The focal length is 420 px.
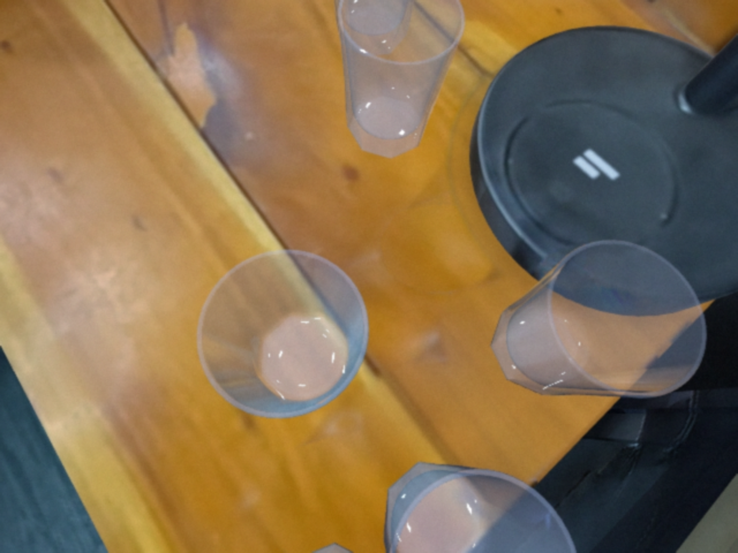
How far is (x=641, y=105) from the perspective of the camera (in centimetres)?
21.5

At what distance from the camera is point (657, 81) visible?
22.3 cm

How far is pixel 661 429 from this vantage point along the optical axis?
0.27 metres

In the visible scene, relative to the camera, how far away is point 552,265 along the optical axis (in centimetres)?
18.9

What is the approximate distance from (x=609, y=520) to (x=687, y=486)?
4.7cm

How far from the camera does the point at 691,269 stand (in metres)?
0.18

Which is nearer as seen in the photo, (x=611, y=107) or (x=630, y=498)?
(x=611, y=107)

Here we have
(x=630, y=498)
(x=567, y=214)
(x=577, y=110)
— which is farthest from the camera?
(x=630, y=498)

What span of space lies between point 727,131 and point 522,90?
10.3 centimetres

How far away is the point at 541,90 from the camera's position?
0.716 feet

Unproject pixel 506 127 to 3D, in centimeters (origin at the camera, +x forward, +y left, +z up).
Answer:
(20.8, -6.8, 7.4)

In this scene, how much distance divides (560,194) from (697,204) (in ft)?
0.21

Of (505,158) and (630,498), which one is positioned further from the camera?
(630,498)

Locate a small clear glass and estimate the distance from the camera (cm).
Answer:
(264, 366), 17.8 cm

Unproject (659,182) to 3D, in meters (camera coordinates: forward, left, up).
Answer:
(0.197, -0.136, 0.044)

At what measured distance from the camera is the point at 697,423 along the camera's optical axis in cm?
25.3

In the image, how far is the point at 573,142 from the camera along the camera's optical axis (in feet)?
0.67
